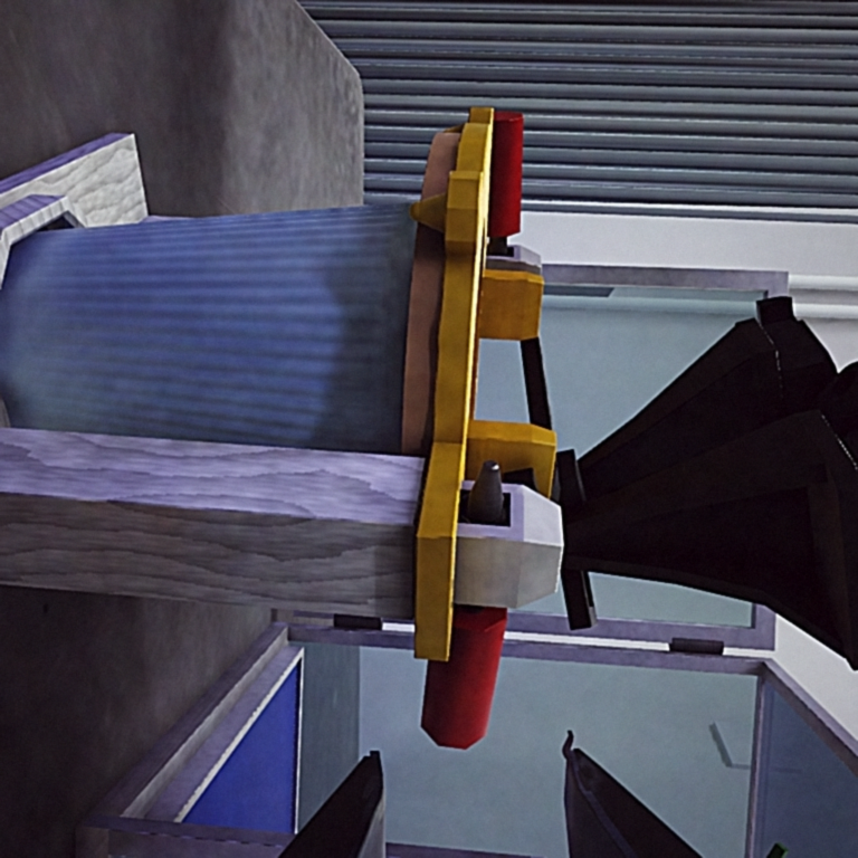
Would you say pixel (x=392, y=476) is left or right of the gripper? I'd say left.
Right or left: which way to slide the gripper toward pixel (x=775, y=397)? Pretty sure it's right.
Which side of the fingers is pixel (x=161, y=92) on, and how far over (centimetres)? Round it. 11 cm to the left.
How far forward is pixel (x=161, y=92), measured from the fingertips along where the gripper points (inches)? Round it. Looks like 8 in.
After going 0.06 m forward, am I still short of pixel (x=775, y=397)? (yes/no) yes
